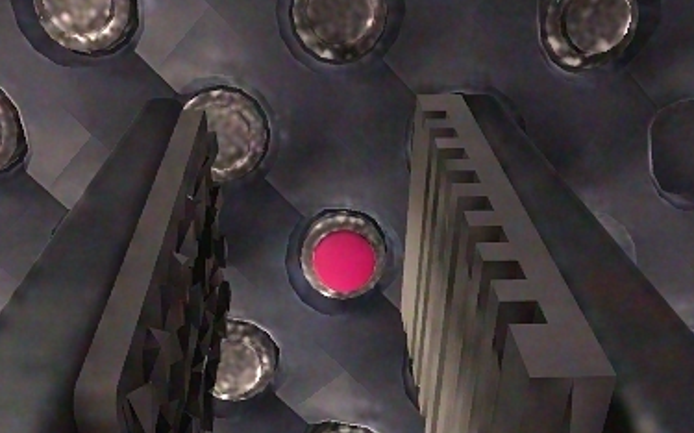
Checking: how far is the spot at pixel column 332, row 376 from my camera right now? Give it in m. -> 0.084
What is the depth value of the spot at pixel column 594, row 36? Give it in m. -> 0.077
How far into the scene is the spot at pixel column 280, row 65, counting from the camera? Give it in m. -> 0.076
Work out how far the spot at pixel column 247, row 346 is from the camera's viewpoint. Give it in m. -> 0.082
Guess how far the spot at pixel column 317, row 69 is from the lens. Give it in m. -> 0.076
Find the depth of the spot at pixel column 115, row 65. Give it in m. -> 0.077
